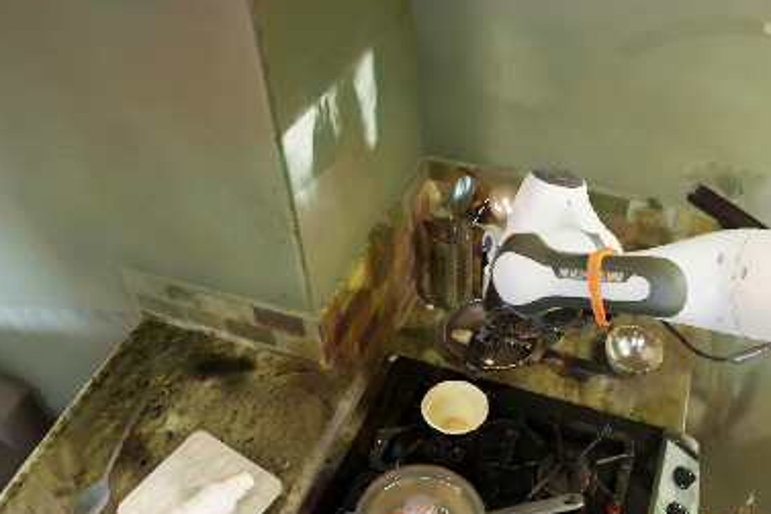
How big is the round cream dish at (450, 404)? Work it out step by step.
True size ≈ 11.6 cm
Opposite edges: (421, 411), (488, 411)
Apparent size = 488 − 421 = 67 px
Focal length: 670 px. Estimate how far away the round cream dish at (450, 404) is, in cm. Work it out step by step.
Depth = focal length × true size ÷ apparent size = 670 × 11.6 ÷ 67 = 116.0 cm
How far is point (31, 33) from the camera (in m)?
0.907
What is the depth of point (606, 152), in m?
1.169
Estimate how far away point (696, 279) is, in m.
0.577
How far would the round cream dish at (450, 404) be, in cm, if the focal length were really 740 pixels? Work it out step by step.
Depth = focal length × true size ÷ apparent size = 740 × 11.6 ÷ 67 = 128.1 cm
